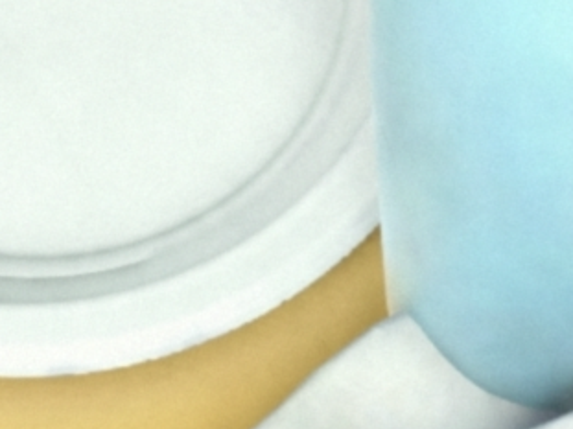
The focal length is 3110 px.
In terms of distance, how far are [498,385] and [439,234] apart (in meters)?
0.05

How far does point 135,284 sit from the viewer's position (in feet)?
1.92

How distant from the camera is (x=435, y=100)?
45.1 centimetres

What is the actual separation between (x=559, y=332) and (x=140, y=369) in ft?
0.37

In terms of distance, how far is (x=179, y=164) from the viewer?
607mm

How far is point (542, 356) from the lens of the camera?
1.691 feet

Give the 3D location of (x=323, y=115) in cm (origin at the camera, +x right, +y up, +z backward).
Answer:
(0.7, 1.9, -60.5)

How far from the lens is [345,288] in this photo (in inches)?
23.45

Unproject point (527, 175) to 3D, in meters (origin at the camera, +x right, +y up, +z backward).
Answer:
(0.035, 0.006, -0.453)

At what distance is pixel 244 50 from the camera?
2.023 ft

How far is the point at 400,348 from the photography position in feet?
1.77

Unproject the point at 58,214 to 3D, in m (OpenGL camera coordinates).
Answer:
(-0.044, 0.000, -0.605)

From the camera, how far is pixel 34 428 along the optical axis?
58.9cm

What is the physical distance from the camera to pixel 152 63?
0.62 metres

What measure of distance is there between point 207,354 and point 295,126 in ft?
0.16
